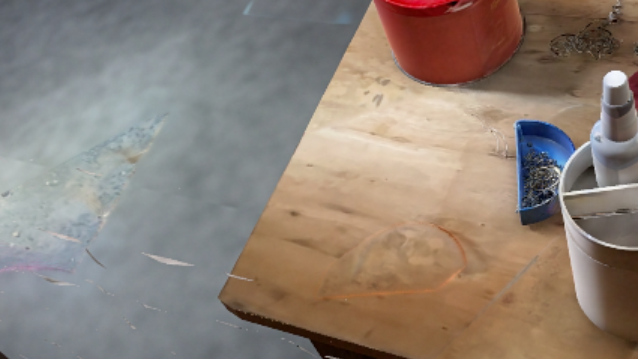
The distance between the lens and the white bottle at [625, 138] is 68cm.
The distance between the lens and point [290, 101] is 207cm.
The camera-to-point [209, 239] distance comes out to 193cm.
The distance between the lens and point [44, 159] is 219cm.
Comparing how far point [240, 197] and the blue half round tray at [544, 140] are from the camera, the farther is point [240, 197].
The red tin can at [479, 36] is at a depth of 95cm.
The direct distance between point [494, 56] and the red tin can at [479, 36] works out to 4cm.
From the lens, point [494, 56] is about 98cm away.
